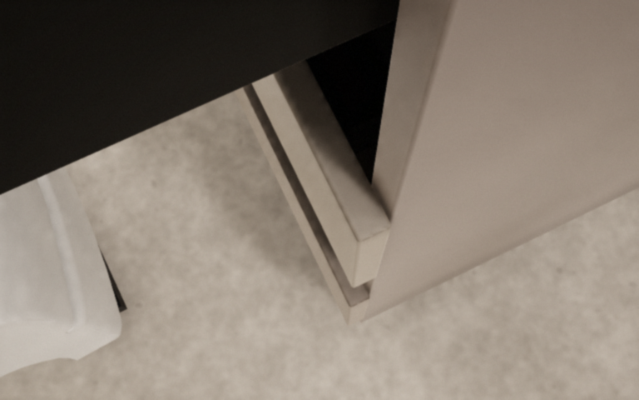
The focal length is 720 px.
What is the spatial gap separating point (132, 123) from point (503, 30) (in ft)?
0.381

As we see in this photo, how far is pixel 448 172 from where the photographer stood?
304mm

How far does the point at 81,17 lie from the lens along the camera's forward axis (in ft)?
0.552

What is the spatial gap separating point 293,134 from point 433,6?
0.232 m

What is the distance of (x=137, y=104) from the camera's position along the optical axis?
217mm

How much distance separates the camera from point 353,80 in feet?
1.579

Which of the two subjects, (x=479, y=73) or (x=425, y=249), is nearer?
(x=479, y=73)

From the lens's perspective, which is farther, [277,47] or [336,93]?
[336,93]

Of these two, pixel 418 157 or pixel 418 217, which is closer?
pixel 418 157

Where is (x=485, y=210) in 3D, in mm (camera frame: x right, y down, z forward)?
(103, 6, 445)

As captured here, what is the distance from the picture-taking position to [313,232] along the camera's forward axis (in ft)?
1.902

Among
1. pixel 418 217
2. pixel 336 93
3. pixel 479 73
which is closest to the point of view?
pixel 479 73

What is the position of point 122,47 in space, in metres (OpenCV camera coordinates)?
(-0.051, -0.040, 0.186)

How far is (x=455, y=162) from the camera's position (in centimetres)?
29.2

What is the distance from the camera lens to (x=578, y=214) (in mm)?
772

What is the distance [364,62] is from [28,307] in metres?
0.352

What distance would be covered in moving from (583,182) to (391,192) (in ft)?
0.935

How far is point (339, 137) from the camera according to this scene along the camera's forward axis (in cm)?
34.7

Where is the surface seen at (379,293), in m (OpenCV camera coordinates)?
(0.051, 0.079, 0.601)

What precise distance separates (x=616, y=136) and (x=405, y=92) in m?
0.241

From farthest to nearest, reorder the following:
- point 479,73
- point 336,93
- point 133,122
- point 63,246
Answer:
point 63,246, point 336,93, point 133,122, point 479,73

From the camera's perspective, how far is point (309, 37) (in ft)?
0.746

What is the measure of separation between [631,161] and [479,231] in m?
0.137
